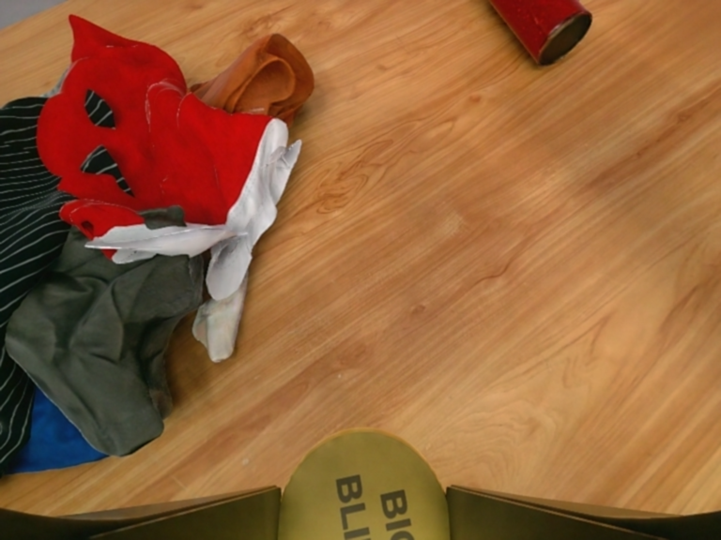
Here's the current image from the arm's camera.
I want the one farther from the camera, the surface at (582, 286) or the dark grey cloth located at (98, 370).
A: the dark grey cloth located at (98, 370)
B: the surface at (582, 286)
B: the surface at (582, 286)

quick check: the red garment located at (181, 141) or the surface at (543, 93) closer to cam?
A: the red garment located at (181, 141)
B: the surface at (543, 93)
A: the red garment located at (181, 141)

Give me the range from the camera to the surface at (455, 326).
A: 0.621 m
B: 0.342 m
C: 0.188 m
C: 0.188 m

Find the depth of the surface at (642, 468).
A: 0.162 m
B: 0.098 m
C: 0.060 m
A: 0.162 m

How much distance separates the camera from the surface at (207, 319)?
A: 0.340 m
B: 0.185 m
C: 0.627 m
B: 0.185 m

